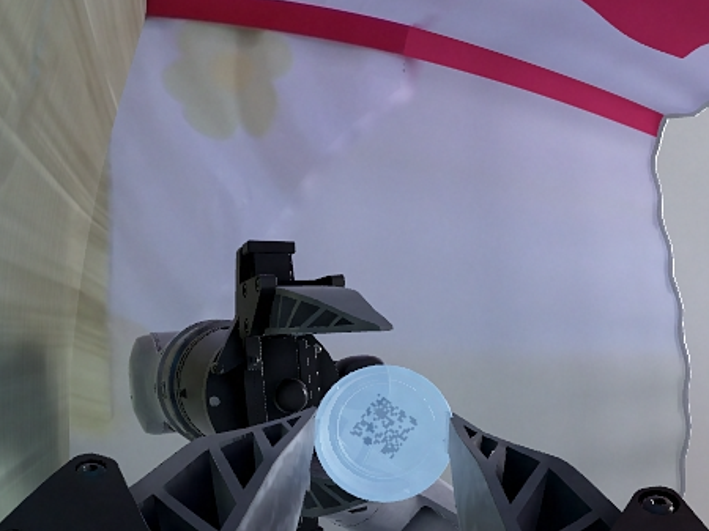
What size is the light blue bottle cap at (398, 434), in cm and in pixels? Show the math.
Physical size ≈ 3.1 cm
Endpoints: (315, 429), (448, 438)
Size in the image = √((448 - 315)² + (438 - 429)²) = 133 px
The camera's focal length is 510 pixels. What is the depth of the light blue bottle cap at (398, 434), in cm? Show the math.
Distance = focal length × physical size / size in the image = 510 × 3.1 / 133 = 11.9 cm
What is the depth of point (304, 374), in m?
0.222
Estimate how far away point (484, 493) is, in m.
0.073
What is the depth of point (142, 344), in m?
0.312
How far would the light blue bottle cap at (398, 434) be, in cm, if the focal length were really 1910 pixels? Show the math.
Distance = focal length × physical size / size in the image = 1910 × 3.1 / 133 = 44.5 cm
